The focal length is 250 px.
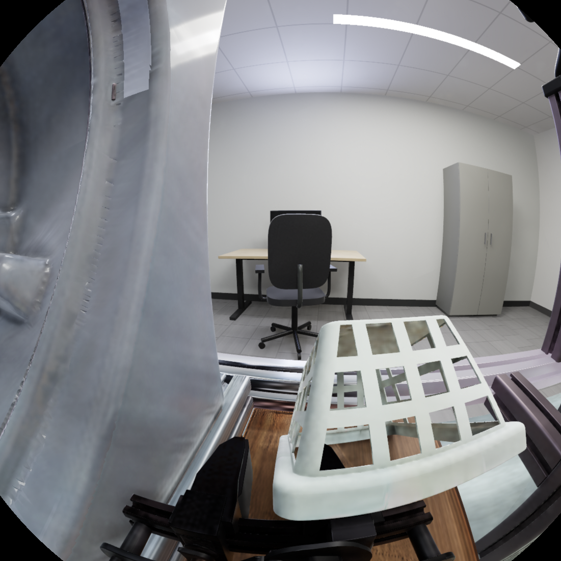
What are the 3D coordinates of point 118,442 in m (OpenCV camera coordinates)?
(-0.061, 0.061, 0.065)

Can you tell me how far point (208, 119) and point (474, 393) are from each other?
0.634 feet

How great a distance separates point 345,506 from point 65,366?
10.8cm

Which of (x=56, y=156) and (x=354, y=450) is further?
(x=354, y=450)

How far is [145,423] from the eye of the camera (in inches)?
3.25

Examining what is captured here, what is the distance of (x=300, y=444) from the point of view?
0.06 m

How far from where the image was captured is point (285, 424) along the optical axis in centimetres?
19.5

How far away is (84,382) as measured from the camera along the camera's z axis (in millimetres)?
66

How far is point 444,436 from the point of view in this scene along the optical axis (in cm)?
10.2

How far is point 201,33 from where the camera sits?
91mm

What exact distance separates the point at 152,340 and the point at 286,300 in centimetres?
177.8

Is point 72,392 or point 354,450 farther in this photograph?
point 354,450

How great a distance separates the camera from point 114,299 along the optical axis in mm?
81

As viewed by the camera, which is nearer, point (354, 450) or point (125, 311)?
point (125, 311)

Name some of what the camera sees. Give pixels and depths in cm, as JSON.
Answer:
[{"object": "white basket", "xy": [392, 341], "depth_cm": 11.6}]

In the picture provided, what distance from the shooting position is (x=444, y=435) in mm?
101

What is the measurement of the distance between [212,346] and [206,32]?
0.686ft

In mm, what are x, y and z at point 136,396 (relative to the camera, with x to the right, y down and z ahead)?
(-58, 46, 80)
